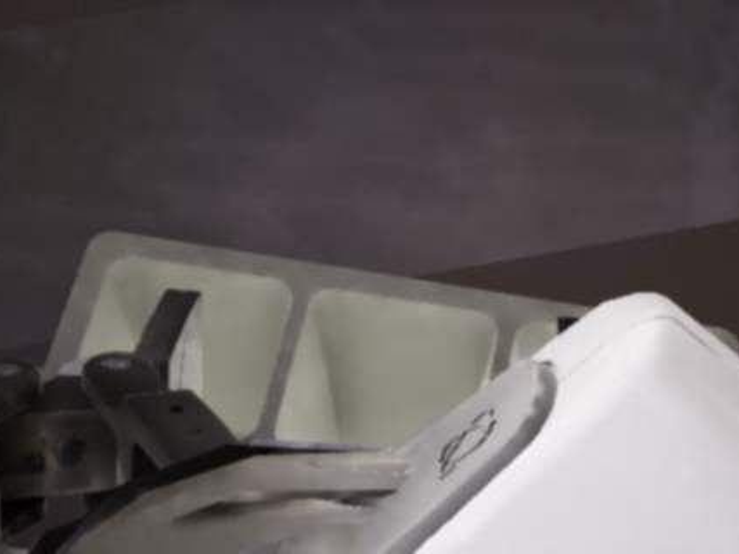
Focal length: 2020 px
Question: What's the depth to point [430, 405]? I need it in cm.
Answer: 43.7 centimetres.

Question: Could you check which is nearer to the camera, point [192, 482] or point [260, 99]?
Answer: Point [192, 482].

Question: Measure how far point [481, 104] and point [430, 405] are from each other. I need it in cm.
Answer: 11.0 centimetres.

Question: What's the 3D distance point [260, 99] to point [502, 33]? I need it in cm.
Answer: 6.7 centimetres.

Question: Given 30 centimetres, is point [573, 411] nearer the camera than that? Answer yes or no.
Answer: Yes.

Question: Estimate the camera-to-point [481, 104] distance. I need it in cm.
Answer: 51.9 centimetres.

